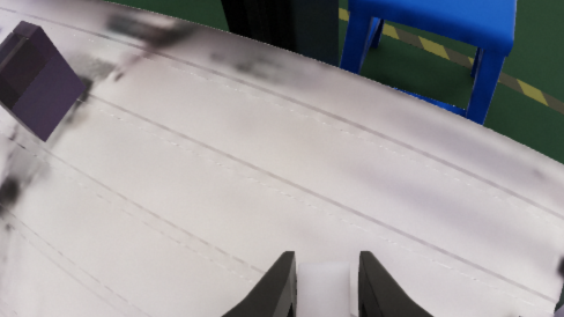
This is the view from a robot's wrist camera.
find the forward offset of the point at x=198, y=133 from the fingertips along the approach axis
Tell me briefly.
Looks like 7.3 cm.

distance left right from fingers to the small dark fixture at pixel x=27, y=54? Reply in plain English.
Roughly 13.4 cm left for the small dark fixture at pixel x=27, y=54.

my fingertips and the point at x=57, y=209: how far apart? Tell me briefly.
Estimated at 13.2 cm.

How far across, left or right, is the point at x=198, y=133 from the jaws? Answer in a sentence.
It comes to 5.7 cm left.

Where along the depth axis is the small dark fixture at pixel x=27, y=54, counting from the camera? Tell me briefly.
Estimated at 14.0 cm.

